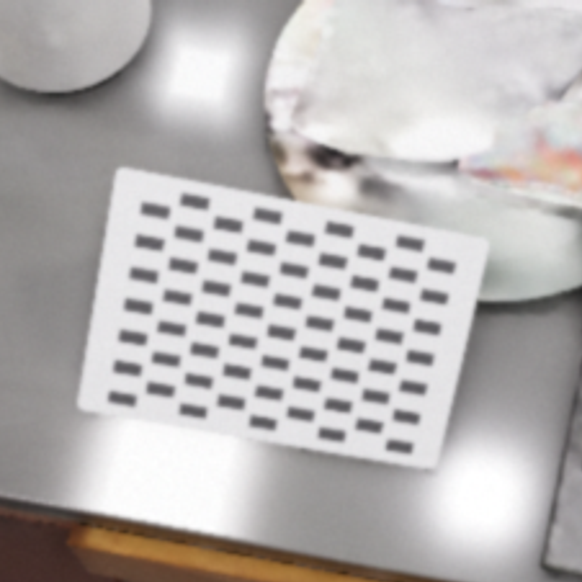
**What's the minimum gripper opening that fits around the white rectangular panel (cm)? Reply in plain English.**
Side to side, the width of the white rectangular panel is about 19.8 centimetres.

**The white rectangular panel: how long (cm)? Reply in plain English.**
The object referred to as the white rectangular panel is roughly 30.7 centimetres long.

